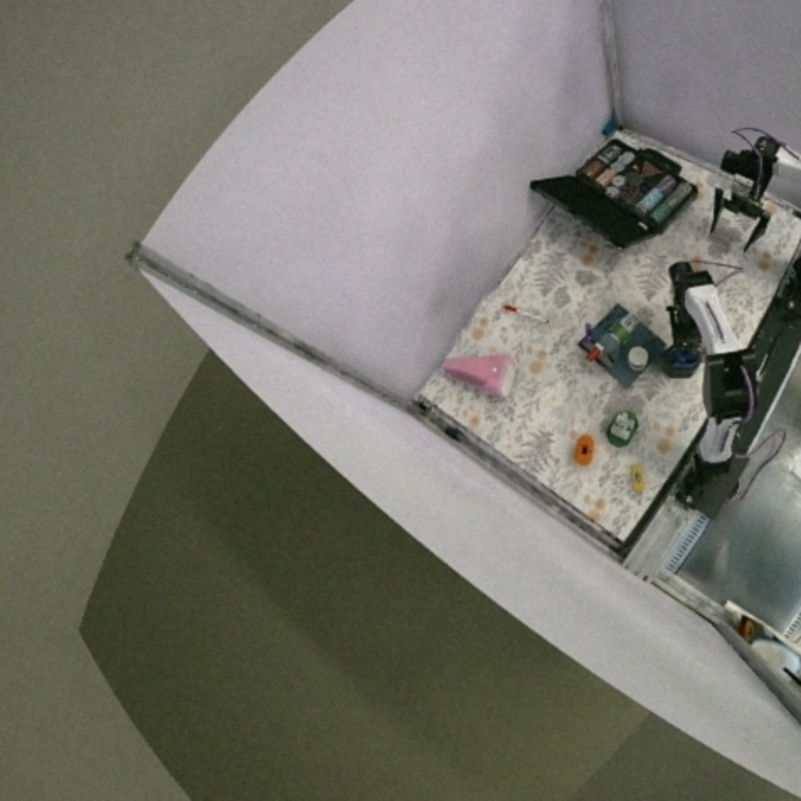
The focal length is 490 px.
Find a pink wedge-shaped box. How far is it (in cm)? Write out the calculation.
Pixel: (468, 369)
Edge pixels: (449, 375), (514, 375)
Size in the image = 514 − 449 = 65 px
Actual size ≈ 18.3 cm
Depth = focal length × actual size ÷ size in the image = 490 × 18.3 ÷ 65 = 138.0 cm
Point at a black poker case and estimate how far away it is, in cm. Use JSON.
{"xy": [613, 212], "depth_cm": 129.4}
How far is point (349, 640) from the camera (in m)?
2.062
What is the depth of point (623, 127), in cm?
148.6
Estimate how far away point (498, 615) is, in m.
1.907
